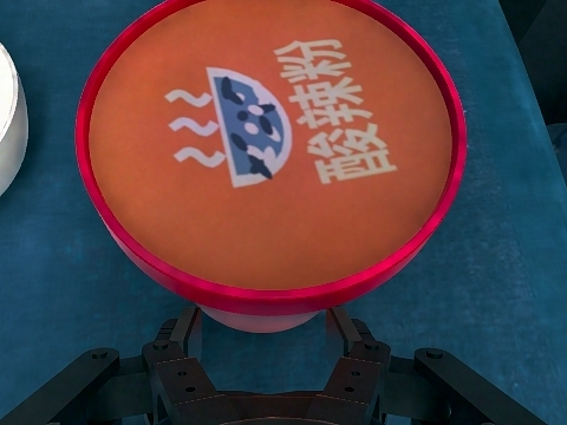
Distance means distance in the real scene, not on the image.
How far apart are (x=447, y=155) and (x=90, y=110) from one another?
10.7cm

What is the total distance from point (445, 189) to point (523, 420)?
0.198 ft

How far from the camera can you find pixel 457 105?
151 millimetres

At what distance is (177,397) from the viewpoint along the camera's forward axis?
119 mm

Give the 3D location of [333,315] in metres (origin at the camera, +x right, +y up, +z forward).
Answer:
(0.019, -0.040, 0.193)

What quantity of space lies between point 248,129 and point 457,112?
0.062m

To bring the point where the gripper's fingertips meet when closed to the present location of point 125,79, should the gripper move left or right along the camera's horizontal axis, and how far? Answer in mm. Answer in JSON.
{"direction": "left", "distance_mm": 42}

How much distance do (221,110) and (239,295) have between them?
0.060 metres

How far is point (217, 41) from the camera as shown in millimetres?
163

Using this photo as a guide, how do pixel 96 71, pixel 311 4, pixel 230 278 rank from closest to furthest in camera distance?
pixel 230 278 < pixel 96 71 < pixel 311 4

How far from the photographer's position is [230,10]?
0.169m

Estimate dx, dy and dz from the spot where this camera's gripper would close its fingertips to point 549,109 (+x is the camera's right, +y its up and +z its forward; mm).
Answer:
(294, 161, 348)

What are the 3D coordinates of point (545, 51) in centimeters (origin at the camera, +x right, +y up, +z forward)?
(23.9, 14.8, 46.8)

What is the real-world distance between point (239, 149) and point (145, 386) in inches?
3.13

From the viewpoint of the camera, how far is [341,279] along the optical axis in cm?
12.5

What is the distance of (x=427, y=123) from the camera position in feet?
0.500

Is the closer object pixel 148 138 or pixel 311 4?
pixel 148 138

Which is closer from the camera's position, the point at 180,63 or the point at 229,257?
the point at 229,257

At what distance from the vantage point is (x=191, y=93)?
15.3cm

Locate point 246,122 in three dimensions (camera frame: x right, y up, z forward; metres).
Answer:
(-0.011, 0.027, 0.149)

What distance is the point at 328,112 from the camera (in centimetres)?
15.2

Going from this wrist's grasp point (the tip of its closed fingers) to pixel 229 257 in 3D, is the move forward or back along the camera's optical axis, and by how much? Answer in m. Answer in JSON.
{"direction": "back", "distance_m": 0.073}

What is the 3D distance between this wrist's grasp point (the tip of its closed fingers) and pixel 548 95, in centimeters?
46.2

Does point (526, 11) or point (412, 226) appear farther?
point (526, 11)

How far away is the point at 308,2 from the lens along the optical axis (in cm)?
17.2

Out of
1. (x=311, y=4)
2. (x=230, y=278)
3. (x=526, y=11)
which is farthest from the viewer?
(x=526, y=11)

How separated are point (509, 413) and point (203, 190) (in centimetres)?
9.7
